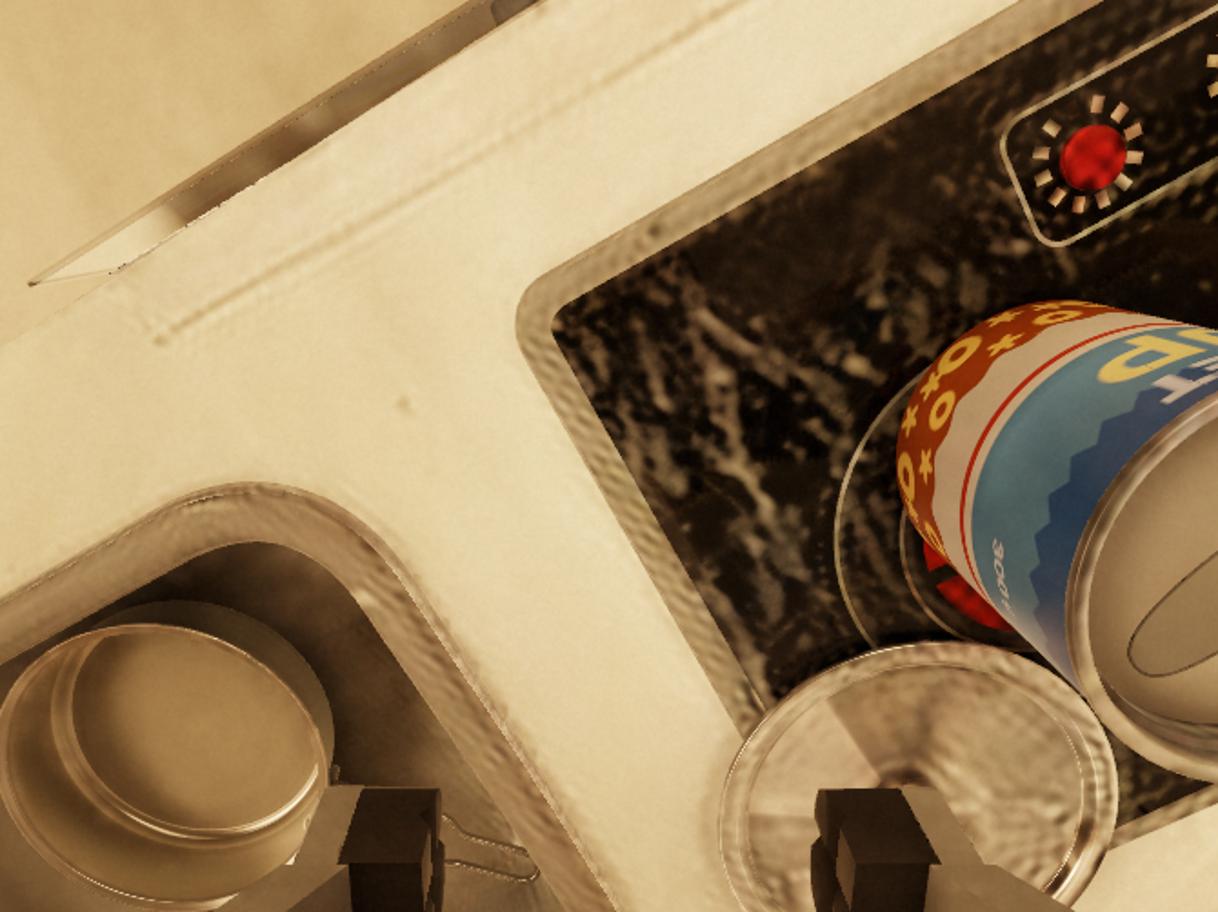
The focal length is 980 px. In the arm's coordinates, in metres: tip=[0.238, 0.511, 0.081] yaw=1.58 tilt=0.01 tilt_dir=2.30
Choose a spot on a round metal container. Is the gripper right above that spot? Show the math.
Round metal container: at (215, 785)
Spot straight below the gripper: (599, 552)
Gap right in the image ≈ -0.121 m
Gap up in the image ≈ -0.104 m
Image right, in the arm's axes = (cos(yaw), sin(yaw)) = (cos(1.58), sin(1.58)) = (-0.009, 1.000)
Image up, in the arm's axes = (-sin(yaw), cos(yaw)) = (-1.000, -0.009)
Move = gap right × image right + gap up × image up = -0.121 × (-0.009, 1.000) + (-0.104) × (-1.000, -0.009) = (0.105, -0.120) m
Target = tip + move = (0.238, 0.511) + (0.105, -0.120) = (0.343, 0.391) m
Distance to move = √(0.105² + (-0.120)²) = 0.159 m
Lined up (within 0.02 m)? 0.159 ≥ 0.02, so no
